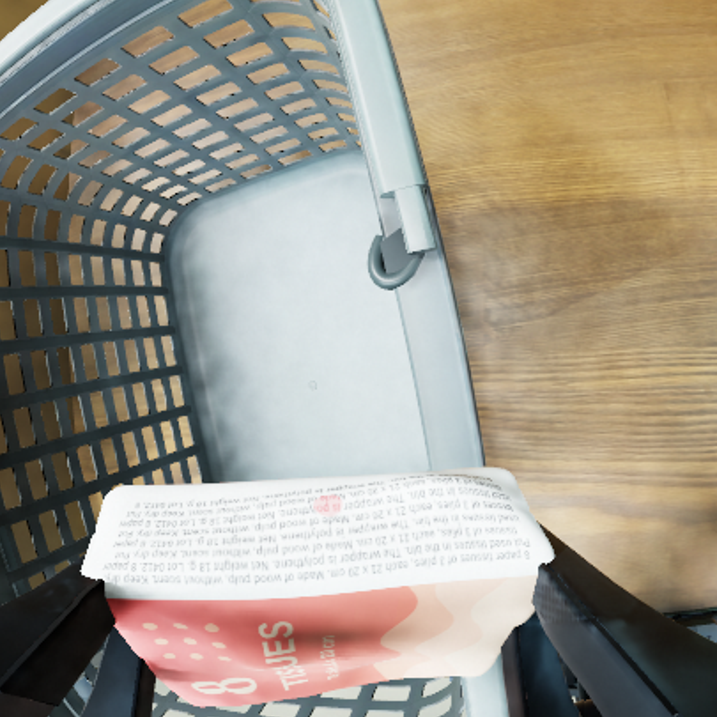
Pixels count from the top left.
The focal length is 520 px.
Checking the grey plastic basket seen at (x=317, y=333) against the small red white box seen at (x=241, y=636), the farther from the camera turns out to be the grey plastic basket.
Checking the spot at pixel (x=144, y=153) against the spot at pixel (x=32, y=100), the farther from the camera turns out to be the spot at pixel (x=144, y=153).
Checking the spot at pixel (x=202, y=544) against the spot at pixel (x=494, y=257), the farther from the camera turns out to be the spot at pixel (x=494, y=257).
